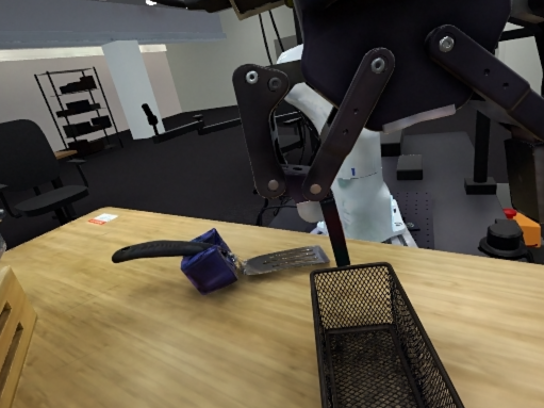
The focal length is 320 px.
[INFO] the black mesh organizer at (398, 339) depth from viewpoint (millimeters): 241
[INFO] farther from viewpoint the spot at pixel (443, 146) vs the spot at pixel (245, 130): spot at pixel (443, 146)
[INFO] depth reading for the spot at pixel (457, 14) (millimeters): 116
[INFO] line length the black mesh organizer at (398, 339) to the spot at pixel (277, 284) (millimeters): 132
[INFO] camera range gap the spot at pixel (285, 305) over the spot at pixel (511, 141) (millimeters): 164
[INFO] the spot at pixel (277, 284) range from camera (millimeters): 338
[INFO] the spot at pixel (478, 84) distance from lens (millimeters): 118
